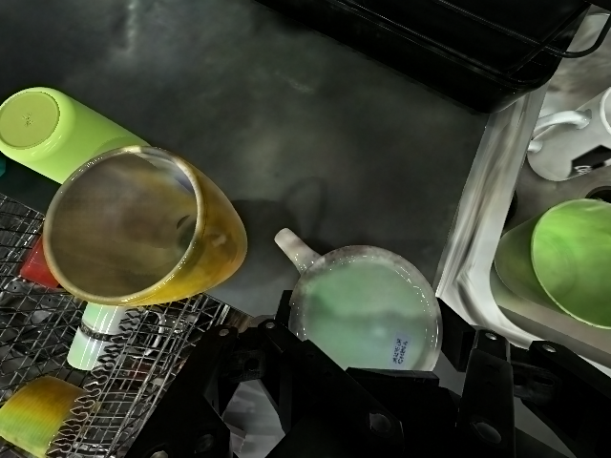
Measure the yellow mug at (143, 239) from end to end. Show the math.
True span ≈ 8.3 cm
Edge pixels: (125, 146), (157, 304)
Span in pixels = √((157 - 125)² + (304 - 146)²) = 161 px
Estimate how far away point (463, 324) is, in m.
0.12
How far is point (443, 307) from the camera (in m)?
0.13
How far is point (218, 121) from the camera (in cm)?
25.8
